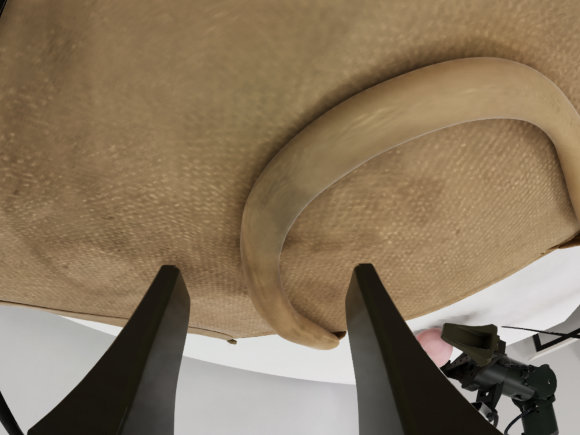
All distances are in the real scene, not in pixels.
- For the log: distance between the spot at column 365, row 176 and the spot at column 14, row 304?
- approx 18.5 centimetres
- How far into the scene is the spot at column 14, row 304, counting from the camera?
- About 12.4 centimetres.
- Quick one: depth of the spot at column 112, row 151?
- Roughly 7.2 centimetres from the viewpoint.
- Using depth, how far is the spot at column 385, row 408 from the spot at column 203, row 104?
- 8.3 centimetres
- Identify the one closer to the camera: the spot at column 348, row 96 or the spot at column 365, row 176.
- Going with the spot at column 348, row 96.
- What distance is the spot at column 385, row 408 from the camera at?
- The camera is 6.6 centimetres from the spot at column 385, row 408.
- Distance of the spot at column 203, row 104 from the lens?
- I'd estimate 6.7 centimetres.
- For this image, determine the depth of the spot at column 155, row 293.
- 8.6 centimetres.
